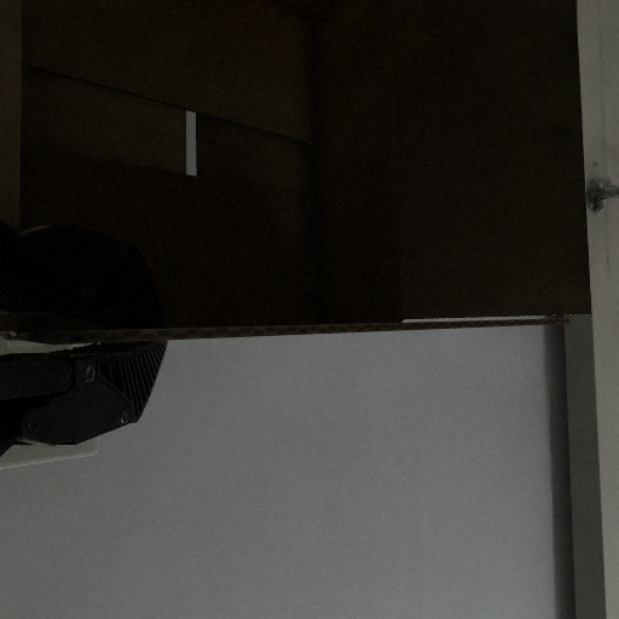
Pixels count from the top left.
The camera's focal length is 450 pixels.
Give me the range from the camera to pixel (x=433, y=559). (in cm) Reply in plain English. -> Somewhere near 57.8 cm.
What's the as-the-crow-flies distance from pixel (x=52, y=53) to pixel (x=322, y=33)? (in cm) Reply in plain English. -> About 19.1 cm.
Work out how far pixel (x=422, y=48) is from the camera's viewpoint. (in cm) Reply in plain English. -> I'd say 26.9 cm.
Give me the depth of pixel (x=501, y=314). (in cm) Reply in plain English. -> Roughly 24.1 cm from the viewpoint.
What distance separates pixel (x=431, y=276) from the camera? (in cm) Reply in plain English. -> Looks like 26.2 cm.
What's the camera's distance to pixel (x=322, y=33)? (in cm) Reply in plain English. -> Close to 34.0 cm.
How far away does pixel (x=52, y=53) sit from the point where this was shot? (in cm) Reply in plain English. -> It's 24.1 cm away.
